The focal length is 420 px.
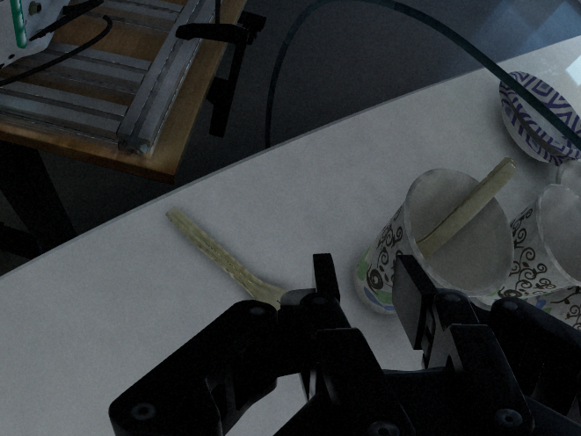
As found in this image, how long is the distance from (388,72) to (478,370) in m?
1.928

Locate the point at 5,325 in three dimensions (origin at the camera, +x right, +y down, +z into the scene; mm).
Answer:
(-209, 78, 254)

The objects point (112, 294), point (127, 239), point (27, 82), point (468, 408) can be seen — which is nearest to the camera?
point (468, 408)

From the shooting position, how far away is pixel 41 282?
276mm

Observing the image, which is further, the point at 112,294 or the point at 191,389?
the point at 112,294

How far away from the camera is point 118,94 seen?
1.558 feet

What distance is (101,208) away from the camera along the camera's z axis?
3.965ft

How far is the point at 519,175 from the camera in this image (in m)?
0.468

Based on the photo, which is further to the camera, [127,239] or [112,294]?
[127,239]

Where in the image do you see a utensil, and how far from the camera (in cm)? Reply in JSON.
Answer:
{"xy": [427, 246], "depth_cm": 30.5}

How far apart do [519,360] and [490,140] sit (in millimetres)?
421

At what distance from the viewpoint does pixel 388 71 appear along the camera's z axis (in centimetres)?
183.1

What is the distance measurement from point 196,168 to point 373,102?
812 millimetres

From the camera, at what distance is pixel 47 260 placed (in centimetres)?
28.4

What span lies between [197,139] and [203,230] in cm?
113.7

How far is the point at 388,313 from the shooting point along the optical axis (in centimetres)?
33.7

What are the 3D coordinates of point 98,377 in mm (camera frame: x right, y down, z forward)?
(-135, 111, 261)

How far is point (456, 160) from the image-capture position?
44.3 cm
